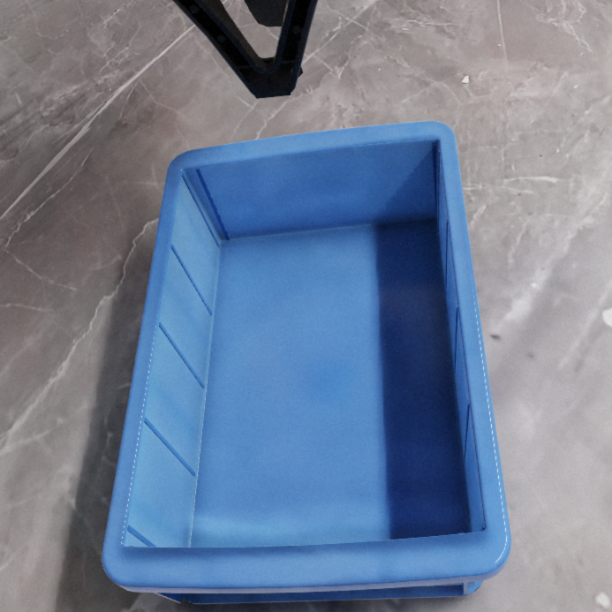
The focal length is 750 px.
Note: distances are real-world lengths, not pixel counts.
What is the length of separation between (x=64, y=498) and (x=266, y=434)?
0.093 m

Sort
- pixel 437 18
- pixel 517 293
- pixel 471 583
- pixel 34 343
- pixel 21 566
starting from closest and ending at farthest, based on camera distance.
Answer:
1. pixel 471 583
2. pixel 21 566
3. pixel 517 293
4. pixel 34 343
5. pixel 437 18

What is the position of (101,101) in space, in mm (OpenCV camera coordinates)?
(-132, -132, 485)

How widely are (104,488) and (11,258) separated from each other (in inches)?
6.22

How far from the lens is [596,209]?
14.47 inches

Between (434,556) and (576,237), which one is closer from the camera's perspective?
(434,556)

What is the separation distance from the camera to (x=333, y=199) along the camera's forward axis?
14.40 inches

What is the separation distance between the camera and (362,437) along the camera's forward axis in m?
0.318

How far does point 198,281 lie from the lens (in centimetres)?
35.4

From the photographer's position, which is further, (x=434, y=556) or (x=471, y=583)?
(x=471, y=583)

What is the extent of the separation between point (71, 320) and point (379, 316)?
0.520 ft

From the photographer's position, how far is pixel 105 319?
38.4 cm

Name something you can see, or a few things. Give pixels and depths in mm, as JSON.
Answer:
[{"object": "blue bin", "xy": [269, 303], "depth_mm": 366}]

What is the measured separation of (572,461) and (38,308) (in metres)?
0.271

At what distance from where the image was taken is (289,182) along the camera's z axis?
0.356m

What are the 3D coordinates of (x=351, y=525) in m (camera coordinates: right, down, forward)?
(0.018, 0.086, 0.298)

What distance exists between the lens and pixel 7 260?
419mm

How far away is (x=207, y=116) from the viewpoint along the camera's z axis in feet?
1.505
